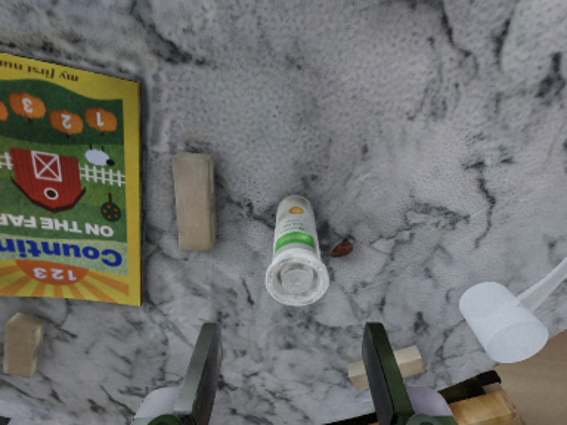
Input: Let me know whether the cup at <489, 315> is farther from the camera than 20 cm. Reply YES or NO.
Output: YES
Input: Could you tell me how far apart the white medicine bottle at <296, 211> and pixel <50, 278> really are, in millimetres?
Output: 217 mm
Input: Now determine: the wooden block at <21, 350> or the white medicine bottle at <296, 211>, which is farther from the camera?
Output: The wooden block
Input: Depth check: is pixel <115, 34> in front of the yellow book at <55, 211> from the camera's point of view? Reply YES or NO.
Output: YES
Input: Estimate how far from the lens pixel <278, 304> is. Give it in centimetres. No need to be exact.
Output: 28 cm
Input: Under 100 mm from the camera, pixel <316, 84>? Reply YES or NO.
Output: NO
